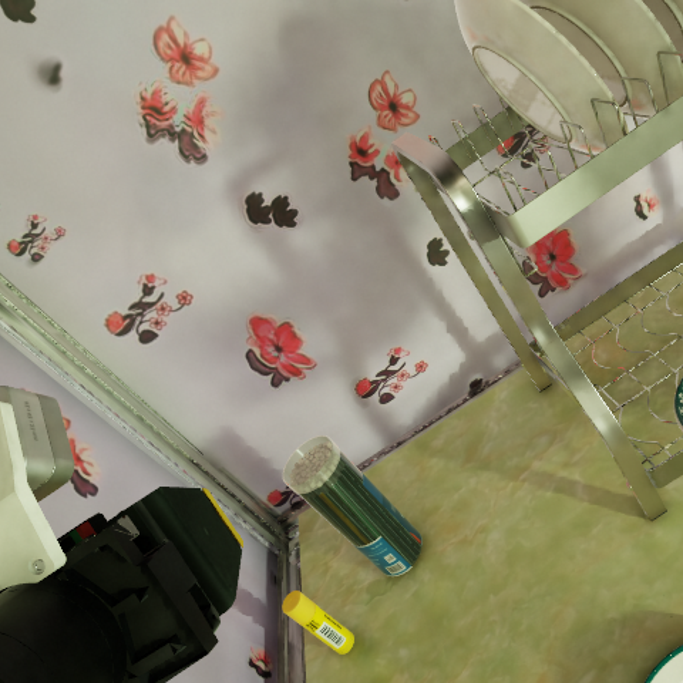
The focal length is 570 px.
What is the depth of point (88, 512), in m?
0.636
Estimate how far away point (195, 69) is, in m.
0.645
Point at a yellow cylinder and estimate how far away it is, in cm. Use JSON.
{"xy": [337, 633], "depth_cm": 64.9}
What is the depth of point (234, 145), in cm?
68.8
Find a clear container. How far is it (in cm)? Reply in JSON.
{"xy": [362, 528], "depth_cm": 65.3}
